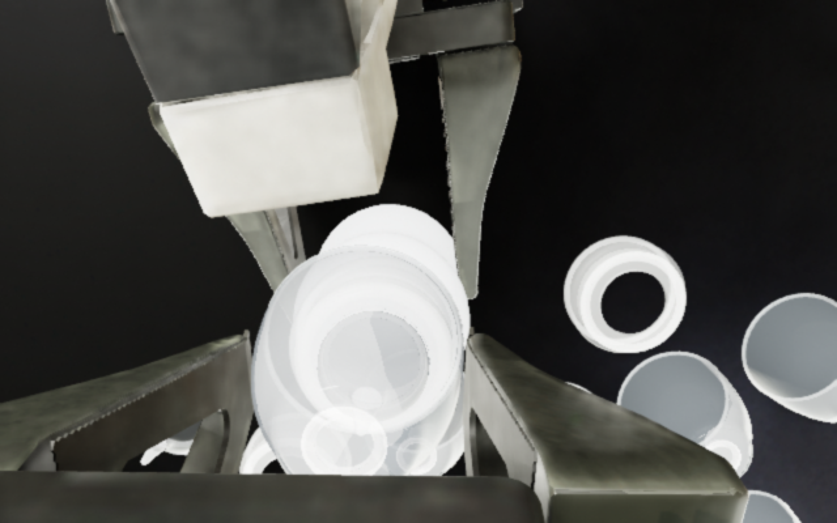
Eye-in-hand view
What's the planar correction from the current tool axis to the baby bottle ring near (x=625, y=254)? Right 8.7 centimetres and down 1.9 centimetres
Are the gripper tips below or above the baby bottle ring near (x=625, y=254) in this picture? Below
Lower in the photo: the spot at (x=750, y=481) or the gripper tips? The spot at (x=750, y=481)
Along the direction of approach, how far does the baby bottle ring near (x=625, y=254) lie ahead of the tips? 10.4 centimetres
